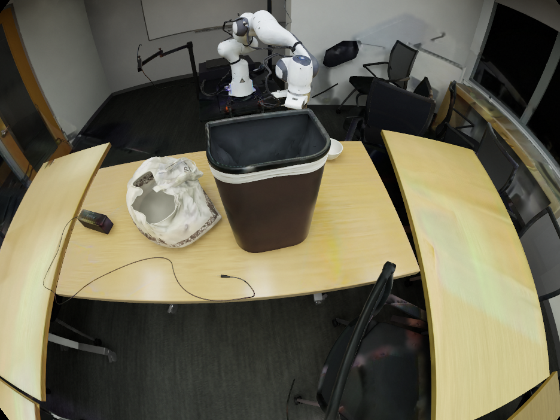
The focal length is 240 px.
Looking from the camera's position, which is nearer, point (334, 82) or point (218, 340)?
point (218, 340)

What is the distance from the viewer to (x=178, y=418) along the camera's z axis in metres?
0.930

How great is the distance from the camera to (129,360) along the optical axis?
3.659 feet

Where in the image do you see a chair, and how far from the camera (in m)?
(387,386), 0.700 m

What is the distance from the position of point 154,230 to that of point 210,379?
1012 mm

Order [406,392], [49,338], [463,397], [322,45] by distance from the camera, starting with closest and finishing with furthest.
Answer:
[463,397]
[406,392]
[49,338]
[322,45]

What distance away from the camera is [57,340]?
32.61 inches

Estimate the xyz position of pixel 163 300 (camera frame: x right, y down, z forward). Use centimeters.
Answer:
(-39.8, 30.7, 70.1)

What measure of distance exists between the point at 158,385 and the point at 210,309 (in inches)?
25.06

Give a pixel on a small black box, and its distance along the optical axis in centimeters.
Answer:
(85, 215), 81.7 centimeters

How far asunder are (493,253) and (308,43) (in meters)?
2.469

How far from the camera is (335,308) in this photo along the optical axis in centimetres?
138.6

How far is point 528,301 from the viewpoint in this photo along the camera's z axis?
61.1cm

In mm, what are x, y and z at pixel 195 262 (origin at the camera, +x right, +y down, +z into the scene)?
(-300, 187, 791)

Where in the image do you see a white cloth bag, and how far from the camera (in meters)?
(166, 221), 0.703 meters

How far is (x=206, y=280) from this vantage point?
0.754 meters

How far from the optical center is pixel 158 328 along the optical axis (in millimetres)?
1272

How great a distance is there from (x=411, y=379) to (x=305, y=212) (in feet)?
2.761

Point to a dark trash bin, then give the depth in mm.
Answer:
(261, 204), 599 mm

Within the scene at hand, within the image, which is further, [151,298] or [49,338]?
[49,338]

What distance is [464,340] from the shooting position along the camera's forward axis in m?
0.575
